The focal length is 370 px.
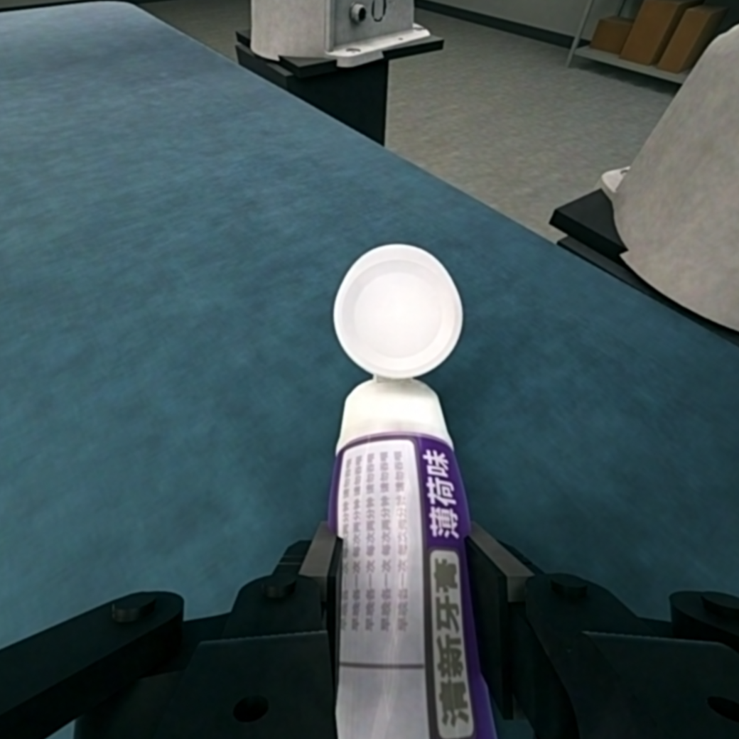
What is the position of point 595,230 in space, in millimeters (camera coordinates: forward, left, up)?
(216, -130, 80)

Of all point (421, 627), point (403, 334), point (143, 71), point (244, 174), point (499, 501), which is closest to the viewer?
point (421, 627)

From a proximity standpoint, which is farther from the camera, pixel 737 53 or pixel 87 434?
pixel 737 53

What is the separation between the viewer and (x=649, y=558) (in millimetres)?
120

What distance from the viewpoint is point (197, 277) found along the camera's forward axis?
7.72 inches

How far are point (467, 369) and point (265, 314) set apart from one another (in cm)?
10.0

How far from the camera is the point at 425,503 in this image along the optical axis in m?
0.082

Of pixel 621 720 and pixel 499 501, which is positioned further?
pixel 499 501

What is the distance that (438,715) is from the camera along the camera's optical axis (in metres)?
0.063

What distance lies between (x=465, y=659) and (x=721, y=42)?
27.4cm

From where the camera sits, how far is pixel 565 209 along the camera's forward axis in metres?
0.229

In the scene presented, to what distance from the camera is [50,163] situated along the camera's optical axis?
26.9 cm

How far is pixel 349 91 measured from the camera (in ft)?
1.478

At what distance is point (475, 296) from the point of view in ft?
0.629

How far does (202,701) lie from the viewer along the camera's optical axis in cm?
2.7

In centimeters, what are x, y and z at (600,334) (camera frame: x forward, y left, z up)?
(17.8, -11.0, 1.7)

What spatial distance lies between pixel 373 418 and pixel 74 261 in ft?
0.688

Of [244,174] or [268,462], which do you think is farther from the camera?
[244,174]

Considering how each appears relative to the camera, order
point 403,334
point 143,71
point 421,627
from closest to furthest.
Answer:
point 421,627, point 403,334, point 143,71

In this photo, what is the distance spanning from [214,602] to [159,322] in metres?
0.126

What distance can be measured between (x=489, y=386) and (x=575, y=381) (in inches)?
1.48

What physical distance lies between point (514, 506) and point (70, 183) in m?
0.335

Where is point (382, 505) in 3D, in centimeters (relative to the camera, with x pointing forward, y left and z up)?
(8.1, -0.3, -3.0)
